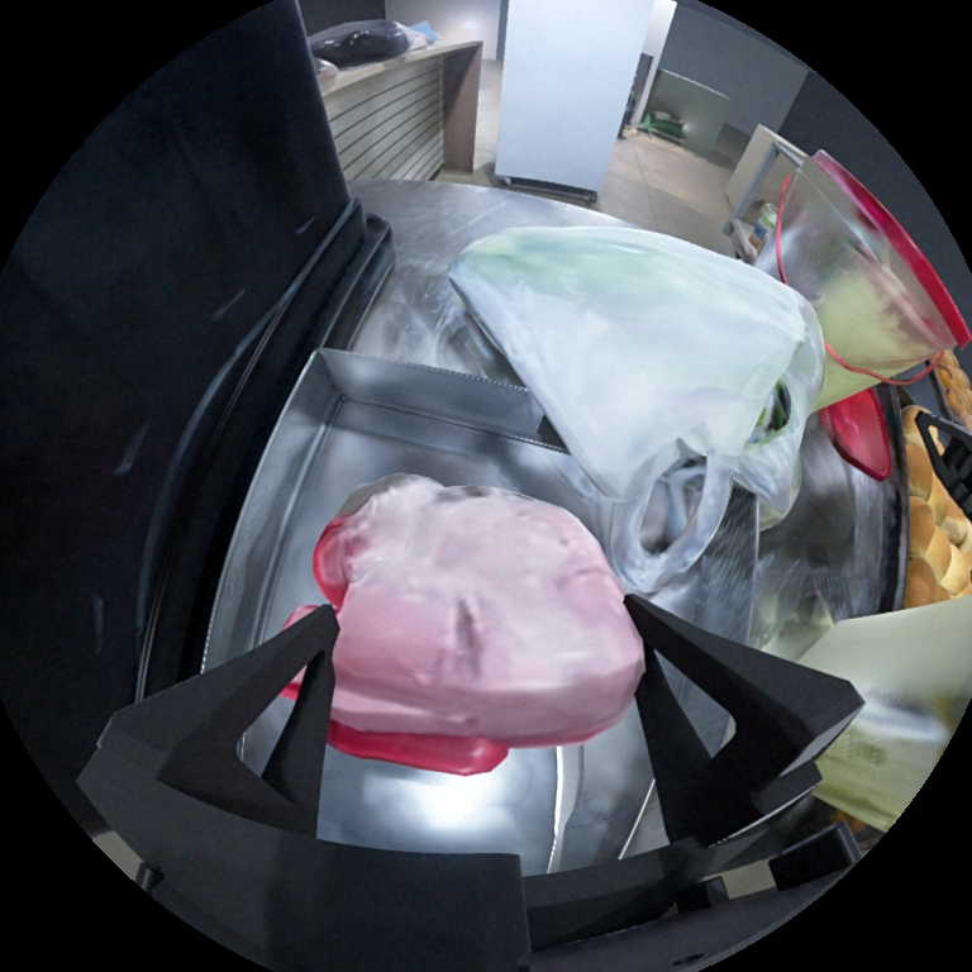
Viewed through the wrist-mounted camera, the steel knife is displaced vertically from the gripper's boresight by 0.157 metres down.
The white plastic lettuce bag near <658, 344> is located 0.161 metres from the end effector's fingertips.
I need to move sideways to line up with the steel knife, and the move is 0.058 metres to the right.
